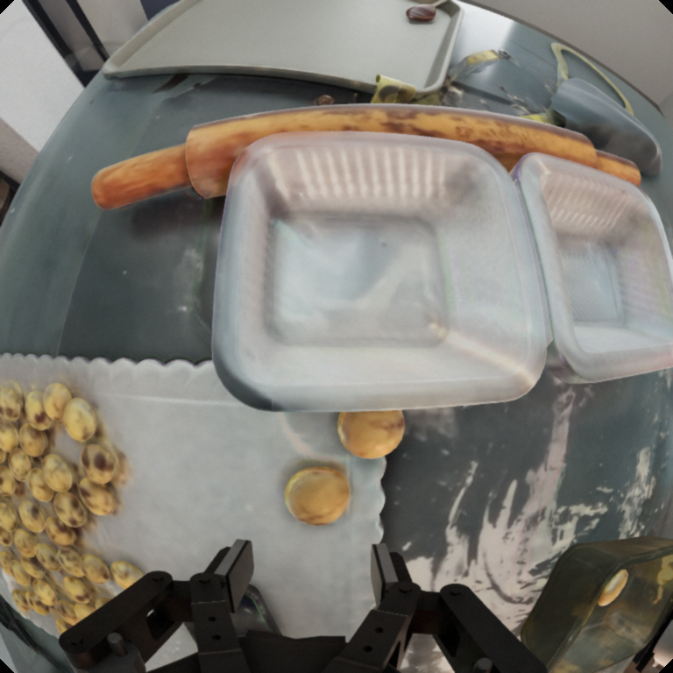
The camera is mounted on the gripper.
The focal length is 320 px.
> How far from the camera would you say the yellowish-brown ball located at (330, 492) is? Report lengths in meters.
About 0.173 m
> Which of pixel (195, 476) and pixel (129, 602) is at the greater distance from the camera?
Pixel (195, 476)
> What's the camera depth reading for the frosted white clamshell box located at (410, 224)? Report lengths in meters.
About 0.196 m
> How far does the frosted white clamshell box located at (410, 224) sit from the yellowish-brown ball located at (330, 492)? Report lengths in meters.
About 0.173 m
